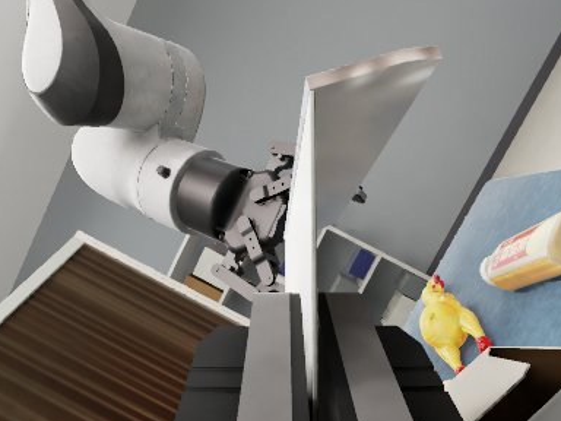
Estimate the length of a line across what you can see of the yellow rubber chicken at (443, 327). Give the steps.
True size ≈ 7.0 cm
Endpoints: (428, 342), (465, 308)
Size in pixels = sqrt((465 - 428)^2 + (342 - 308)^2) = 50 px
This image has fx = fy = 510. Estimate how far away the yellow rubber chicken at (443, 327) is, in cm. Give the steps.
Depth = focal length * true size / size in pixels = 510 * 7.0 / 50 = 71.4 cm
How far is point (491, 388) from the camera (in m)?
0.117
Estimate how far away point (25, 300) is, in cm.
109.6
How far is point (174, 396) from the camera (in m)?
1.060
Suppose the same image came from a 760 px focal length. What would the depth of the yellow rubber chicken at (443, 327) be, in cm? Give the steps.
Depth = focal length * true size / size in pixels = 760 * 7.0 / 50 = 106.4 cm
